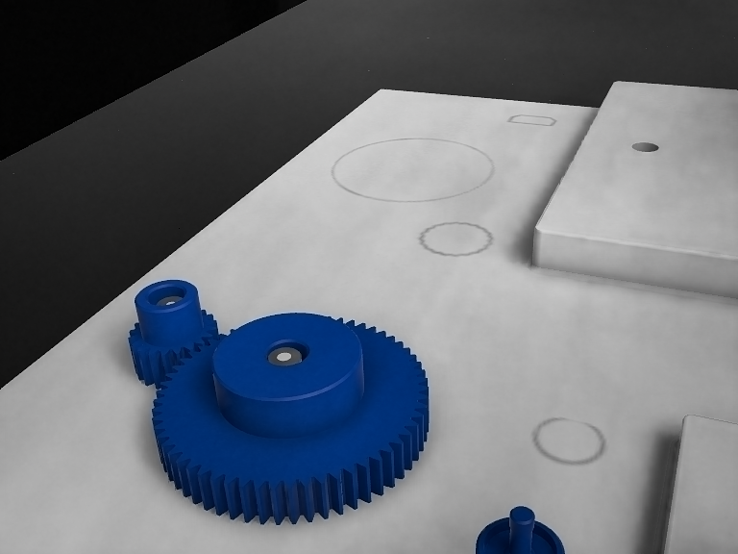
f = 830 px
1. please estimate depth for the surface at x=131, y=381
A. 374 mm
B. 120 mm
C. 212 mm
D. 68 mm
C
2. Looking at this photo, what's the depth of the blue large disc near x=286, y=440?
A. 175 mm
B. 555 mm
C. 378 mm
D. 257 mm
A
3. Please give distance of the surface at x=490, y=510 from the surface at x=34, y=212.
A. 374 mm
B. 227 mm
B
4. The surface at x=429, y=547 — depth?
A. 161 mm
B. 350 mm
A
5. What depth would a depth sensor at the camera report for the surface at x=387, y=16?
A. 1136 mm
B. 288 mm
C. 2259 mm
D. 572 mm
D
